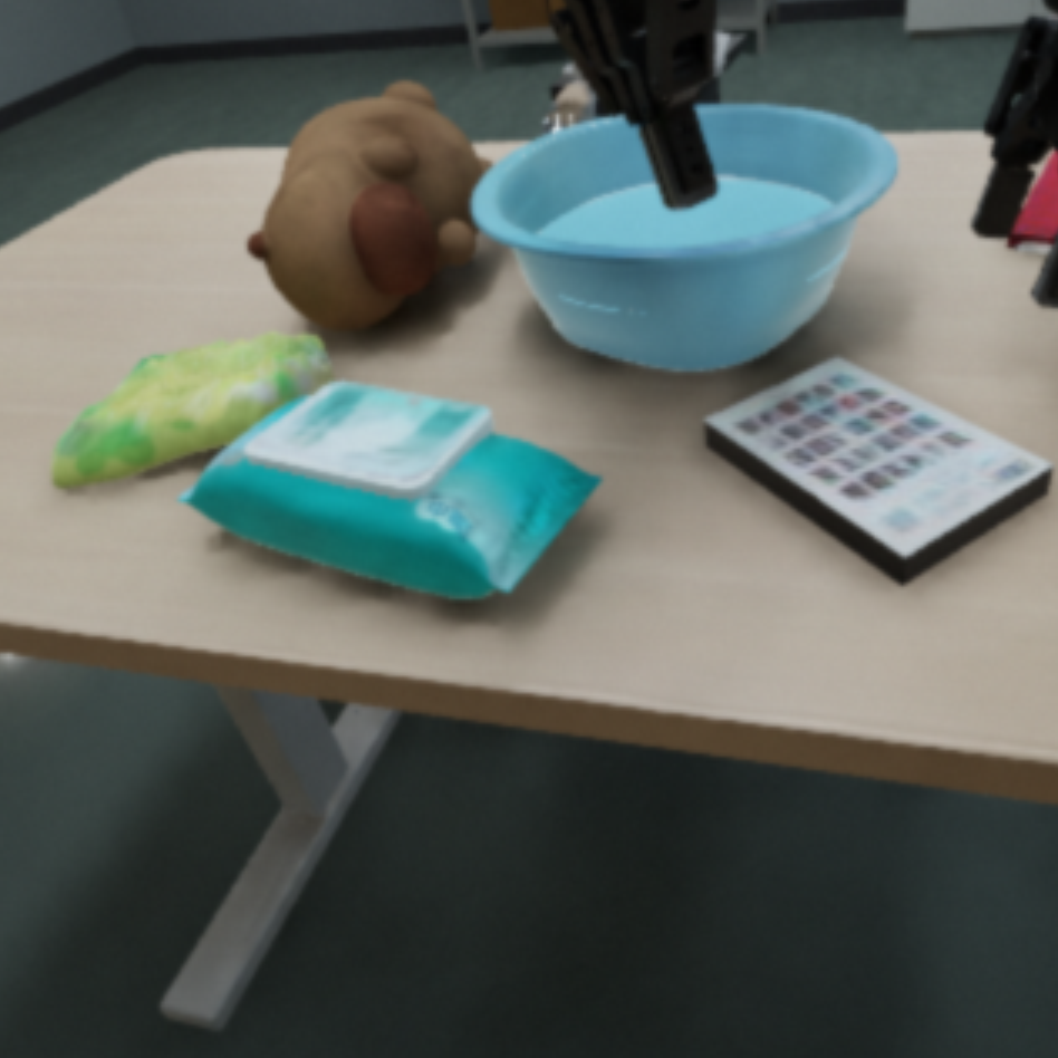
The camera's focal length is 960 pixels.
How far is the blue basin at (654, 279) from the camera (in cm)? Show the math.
Real size ≈ 20.5 cm
Edges: (492, 237), (850, 237)
Size in the image = 850 − 492 = 358 px
Depth = focal length × real size ÷ size in the image = 960 × 20.5 ÷ 358 = 55.0 cm
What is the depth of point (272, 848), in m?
1.161
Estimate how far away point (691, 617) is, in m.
0.422
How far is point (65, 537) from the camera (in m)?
0.518
